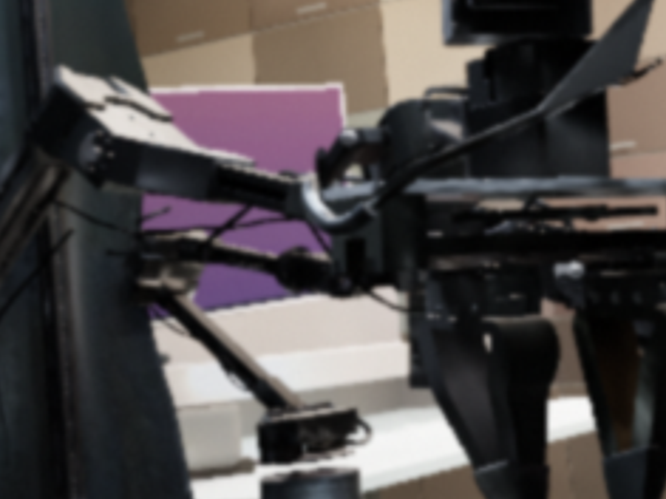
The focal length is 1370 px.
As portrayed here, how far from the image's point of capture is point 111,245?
5.126 ft

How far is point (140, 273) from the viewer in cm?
151.3

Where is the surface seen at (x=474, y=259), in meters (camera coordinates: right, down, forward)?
(0.043, 0.003, 0.410)

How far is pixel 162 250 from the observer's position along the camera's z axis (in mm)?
1502

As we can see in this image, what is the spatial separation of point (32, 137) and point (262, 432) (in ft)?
1.96

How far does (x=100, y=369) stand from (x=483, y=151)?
3.630 ft

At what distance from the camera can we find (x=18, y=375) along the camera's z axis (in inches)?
52.90

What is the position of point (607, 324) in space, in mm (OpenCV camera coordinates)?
(95, 26, 469)

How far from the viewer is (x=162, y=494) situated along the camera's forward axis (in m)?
1.51

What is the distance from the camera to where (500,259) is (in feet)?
1.36

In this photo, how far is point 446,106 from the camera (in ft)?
1.65

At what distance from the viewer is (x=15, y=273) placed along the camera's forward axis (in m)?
1.35

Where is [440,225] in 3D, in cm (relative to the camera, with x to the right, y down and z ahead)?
(6.2, -1.4, 77.7)

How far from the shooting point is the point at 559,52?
0.43 meters
